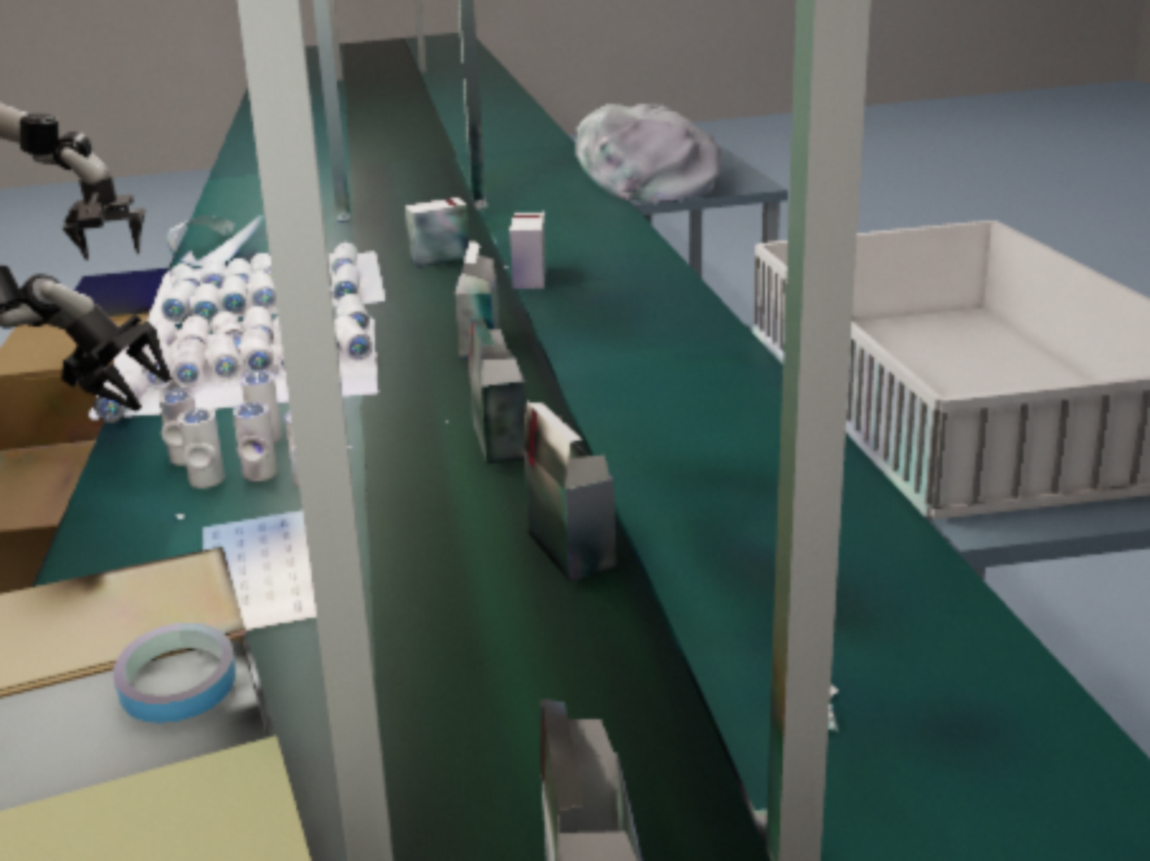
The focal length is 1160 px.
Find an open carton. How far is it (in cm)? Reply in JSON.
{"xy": [596, 821], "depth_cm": 88.9}
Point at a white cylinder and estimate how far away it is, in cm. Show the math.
Pixel: (196, 454)
Edge pixels: (195, 408), (208, 488)
Size in pixels = √((208 − 195)² + (488 − 408)²) = 81 px
Actual size ≈ 11.1 cm
Distance from the camera = focal length × actual size / size in pixels = 1160 × 11.1 / 81 = 159.0 cm
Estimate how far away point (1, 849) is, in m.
0.771
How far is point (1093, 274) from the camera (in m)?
1.600
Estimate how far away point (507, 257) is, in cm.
236.1
